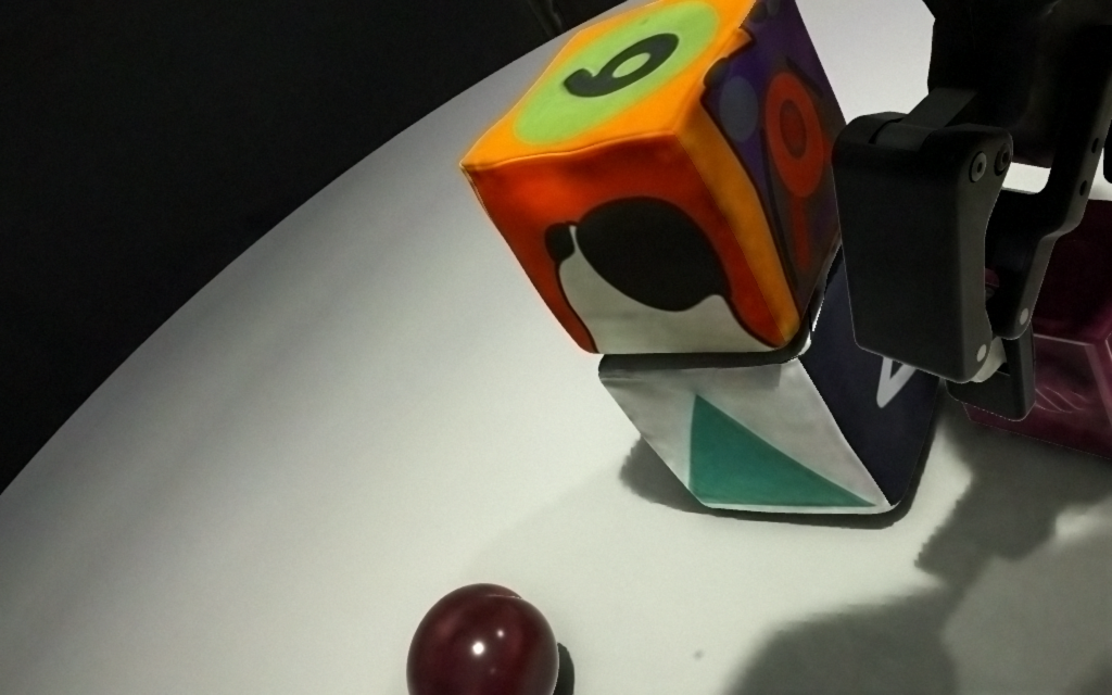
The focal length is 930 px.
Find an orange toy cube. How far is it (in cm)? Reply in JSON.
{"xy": [672, 241], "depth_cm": 24.2}
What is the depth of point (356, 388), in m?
0.569
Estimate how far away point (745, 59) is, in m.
0.240
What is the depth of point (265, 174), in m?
1.021
